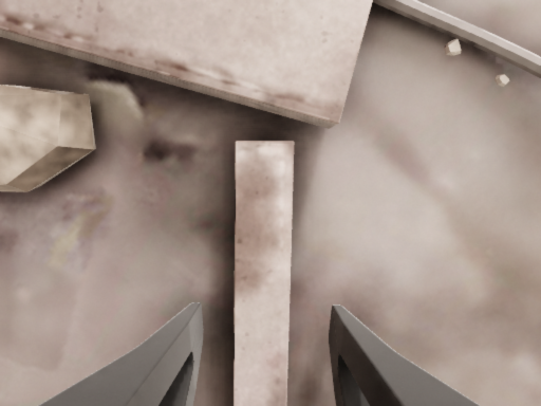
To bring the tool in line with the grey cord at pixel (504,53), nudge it right.
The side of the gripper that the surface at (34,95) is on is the left.
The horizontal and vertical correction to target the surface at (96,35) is 4.2 centimeters left and 8.2 centimeters up.
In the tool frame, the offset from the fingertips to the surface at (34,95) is 6.3 centimeters left, 6.7 centimeters up and 1.1 centimeters forward.
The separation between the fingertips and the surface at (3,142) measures 9.1 centimeters.
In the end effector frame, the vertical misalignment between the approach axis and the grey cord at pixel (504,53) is 7.8 centimeters up.
